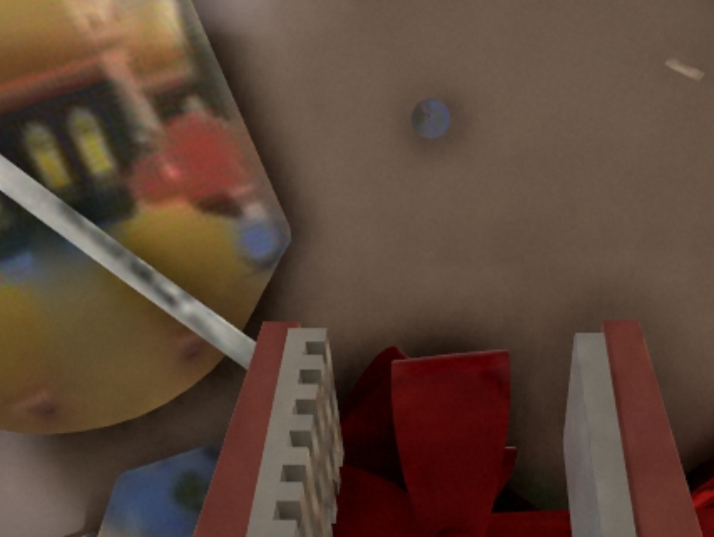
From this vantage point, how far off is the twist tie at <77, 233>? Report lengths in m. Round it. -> That's 0.12 meters.
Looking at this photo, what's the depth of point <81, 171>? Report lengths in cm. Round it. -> Its depth is about 12 centimeters.
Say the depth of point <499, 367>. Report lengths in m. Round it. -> Its depth is about 0.11 meters.
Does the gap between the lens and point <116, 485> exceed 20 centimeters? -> No
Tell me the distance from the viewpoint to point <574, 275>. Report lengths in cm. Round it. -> Looks like 13 centimeters.
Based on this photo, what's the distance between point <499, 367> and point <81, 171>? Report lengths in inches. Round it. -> I get 2 inches.
